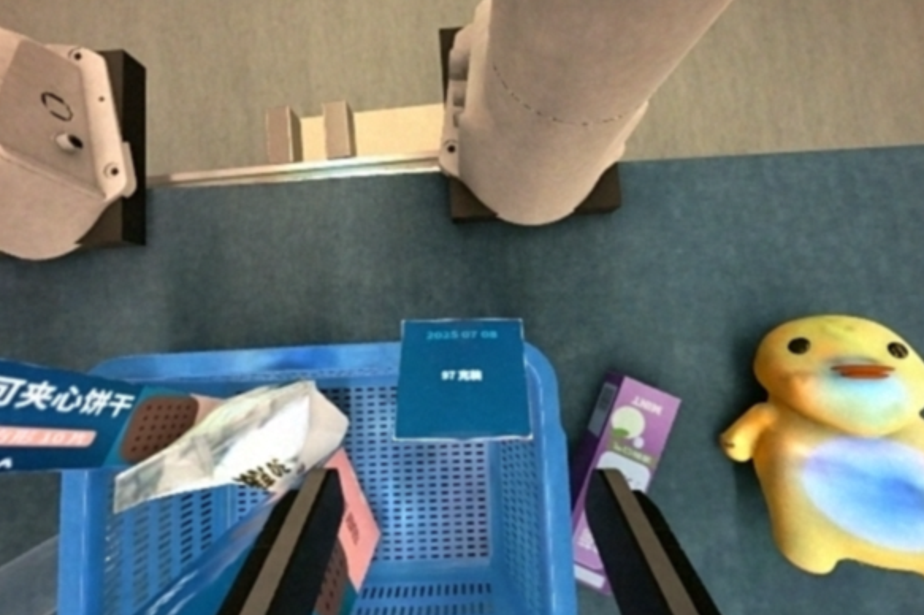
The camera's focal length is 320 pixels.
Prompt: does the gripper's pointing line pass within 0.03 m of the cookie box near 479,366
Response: yes

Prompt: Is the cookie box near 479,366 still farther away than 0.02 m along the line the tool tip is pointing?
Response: yes

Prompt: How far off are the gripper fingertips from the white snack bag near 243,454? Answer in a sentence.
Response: The white snack bag near 243,454 sits 0.189 m from the gripper's fingertips.

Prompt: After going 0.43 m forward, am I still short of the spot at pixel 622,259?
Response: no

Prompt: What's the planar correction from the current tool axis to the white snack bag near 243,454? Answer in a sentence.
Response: Aligning the claw with the white snack bag near 243,454 in gripper coordinates takes 0.145 m to the left and 0.086 m down.

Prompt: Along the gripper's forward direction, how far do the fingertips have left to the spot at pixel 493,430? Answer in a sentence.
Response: Along the tool axis, the spot at pixel 493,430 sits beyond the tool tip by 0.020 m.

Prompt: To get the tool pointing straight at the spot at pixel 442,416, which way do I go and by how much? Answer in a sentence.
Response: The sideways and vertical offset from the gripper's axis to the spot at pixel 442,416 is 0.008 m to the left and 0.003 m up.

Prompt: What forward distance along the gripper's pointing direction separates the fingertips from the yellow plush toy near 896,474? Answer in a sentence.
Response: The forward offset of the yellow plush toy from the gripper's fingertips along the approach axis is 0.083 m.

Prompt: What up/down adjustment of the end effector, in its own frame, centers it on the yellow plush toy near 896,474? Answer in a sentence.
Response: The TCP, moving up or down in the gripper's own frame to center on the yellow plush toy near 896,474, needs to go 0.104 m down.

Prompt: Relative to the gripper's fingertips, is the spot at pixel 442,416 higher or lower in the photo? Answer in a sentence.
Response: The spot at pixel 442,416 is higher in the photo.

